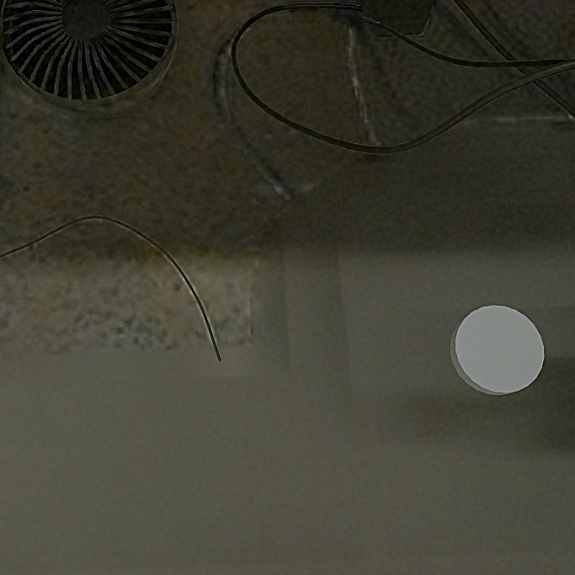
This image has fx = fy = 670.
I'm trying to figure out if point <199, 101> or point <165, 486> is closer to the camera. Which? point <165, 486>
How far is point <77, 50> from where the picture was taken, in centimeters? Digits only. 78.5
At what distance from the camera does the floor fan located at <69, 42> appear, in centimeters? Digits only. 75.4
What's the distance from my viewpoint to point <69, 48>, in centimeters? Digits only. 75.4
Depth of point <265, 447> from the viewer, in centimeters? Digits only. 72.7
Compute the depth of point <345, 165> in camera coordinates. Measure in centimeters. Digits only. 82.2
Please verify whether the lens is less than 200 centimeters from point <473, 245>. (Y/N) Y.
